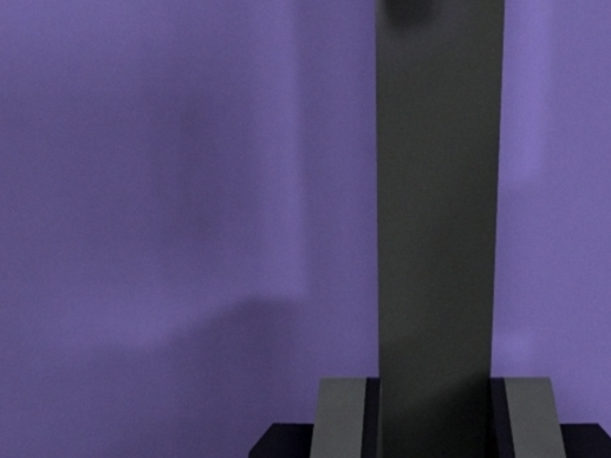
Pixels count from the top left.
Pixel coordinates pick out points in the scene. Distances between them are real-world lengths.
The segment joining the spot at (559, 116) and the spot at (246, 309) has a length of 5 cm.
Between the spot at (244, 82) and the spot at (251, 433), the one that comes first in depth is the spot at (244, 82).
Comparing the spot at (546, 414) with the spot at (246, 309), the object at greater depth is the spot at (246, 309).
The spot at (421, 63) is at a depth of 13 cm.
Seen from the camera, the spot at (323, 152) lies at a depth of 17 cm.
